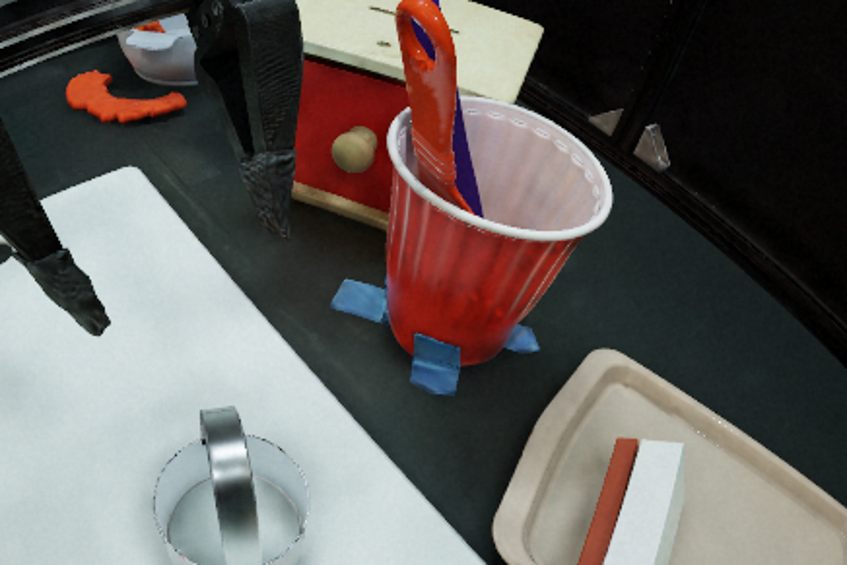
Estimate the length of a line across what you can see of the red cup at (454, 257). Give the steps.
Actual span ~ 13.4 cm
Edge pixels: (406, 351), (530, 110)
Span in the image = sqrt((530 - 406)**2 + (351 - 110)**2) = 271 px
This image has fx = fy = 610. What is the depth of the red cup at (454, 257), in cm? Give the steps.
Distance = focal length * actual span / span in the image = 610 * 13.4 / 271 = 30.2 cm
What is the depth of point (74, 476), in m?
0.237
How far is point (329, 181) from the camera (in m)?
0.363
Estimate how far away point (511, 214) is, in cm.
30.8
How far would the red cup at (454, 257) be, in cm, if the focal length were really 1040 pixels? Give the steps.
Distance = focal length * actual span / span in the image = 1040 * 13.4 / 271 = 51.4 cm
